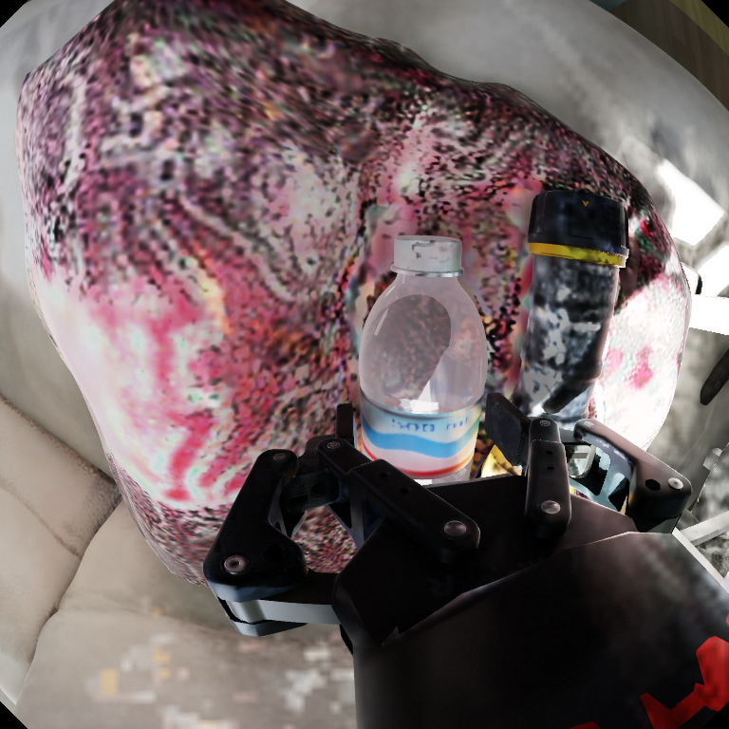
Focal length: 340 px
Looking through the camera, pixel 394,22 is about 15.0 centimeters away.
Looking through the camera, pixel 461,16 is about 14.2 centimeters away.
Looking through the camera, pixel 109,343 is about 9.3 centimeters away.
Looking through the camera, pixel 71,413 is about 28.1 centimeters away.
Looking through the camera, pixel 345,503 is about 11.7 centimeters away.
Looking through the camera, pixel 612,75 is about 14.7 centimeters away.
